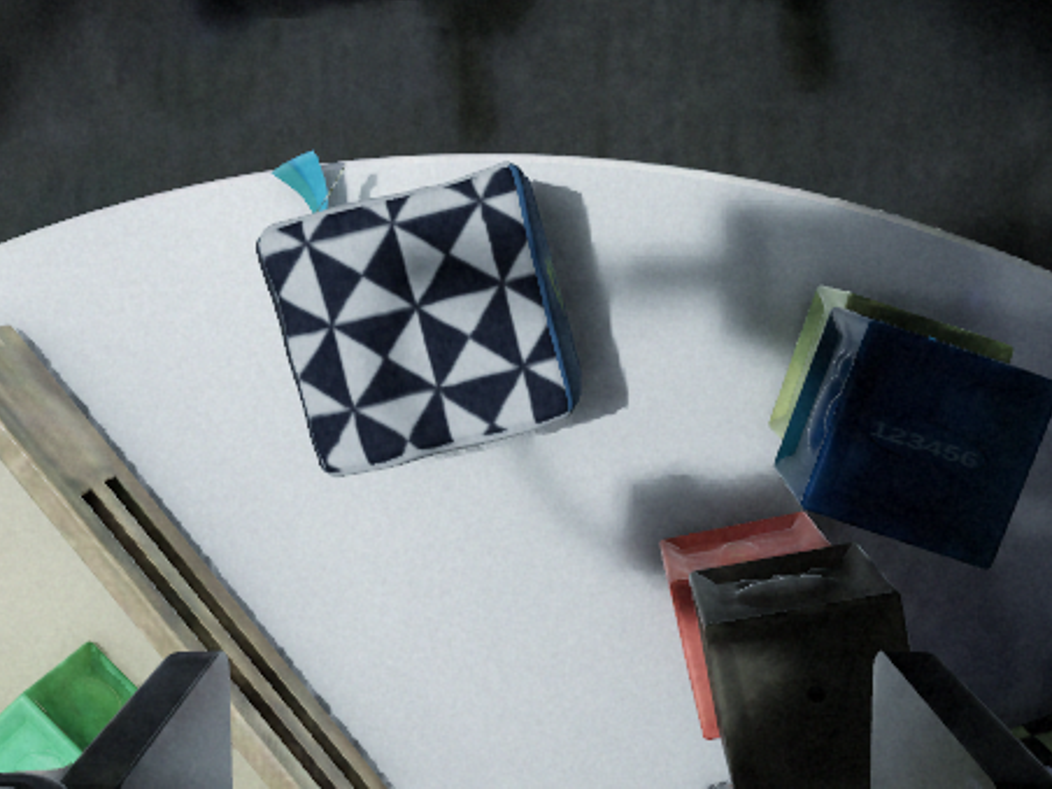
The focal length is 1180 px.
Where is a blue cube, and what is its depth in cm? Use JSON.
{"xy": [941, 445], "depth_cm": 31.5}
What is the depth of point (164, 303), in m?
0.428
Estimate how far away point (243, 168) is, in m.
1.164
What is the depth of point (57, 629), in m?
0.438
